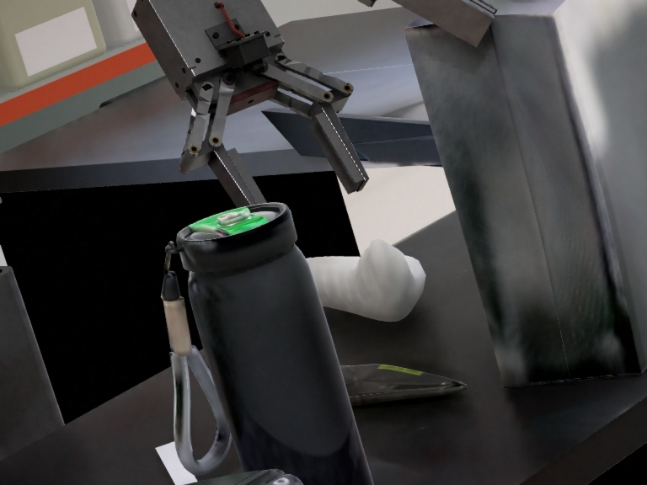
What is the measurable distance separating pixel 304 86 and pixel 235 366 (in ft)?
1.78

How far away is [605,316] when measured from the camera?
1.54 meters

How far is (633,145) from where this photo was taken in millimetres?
1581

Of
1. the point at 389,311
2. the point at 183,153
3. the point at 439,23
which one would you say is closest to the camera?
the point at 439,23

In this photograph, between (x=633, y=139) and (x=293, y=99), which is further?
(x=293, y=99)

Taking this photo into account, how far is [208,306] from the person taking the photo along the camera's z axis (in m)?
1.39

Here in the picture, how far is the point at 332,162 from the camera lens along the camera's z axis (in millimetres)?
1909

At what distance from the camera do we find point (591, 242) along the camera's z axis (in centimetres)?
153.3

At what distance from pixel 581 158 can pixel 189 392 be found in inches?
10.98

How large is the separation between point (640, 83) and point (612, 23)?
1.95 inches

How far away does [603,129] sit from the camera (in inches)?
60.42

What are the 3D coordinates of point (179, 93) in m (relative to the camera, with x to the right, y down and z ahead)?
(-0.107, -0.111, 1.908)

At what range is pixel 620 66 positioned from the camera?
158.4cm

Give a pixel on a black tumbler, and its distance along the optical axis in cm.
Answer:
(273, 369), 139.1 cm

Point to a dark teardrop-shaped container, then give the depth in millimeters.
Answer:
(380,386), 1641 millimeters

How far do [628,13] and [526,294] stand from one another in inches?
7.63

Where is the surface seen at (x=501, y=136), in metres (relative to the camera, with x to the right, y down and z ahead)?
(0.108, -0.064, 1.544)

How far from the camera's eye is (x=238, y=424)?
141.0 cm

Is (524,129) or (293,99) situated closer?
(524,129)
